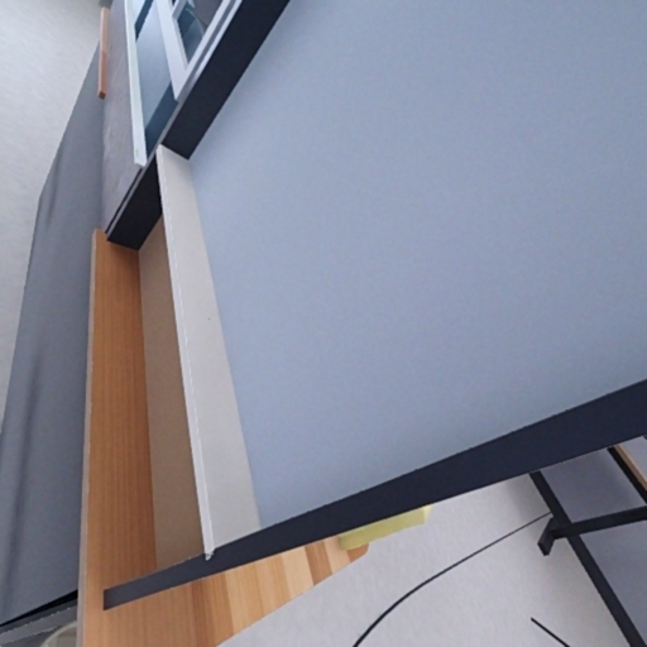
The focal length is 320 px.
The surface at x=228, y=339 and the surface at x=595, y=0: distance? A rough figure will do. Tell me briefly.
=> I get 22 cm.
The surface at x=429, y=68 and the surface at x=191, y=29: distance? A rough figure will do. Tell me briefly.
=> I get 50 cm.
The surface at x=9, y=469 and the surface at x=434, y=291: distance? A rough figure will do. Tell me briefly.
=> I get 66 cm.
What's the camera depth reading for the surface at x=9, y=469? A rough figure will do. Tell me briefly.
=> 48 cm or so.
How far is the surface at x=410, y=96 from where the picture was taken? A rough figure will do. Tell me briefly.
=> That's 15 cm.
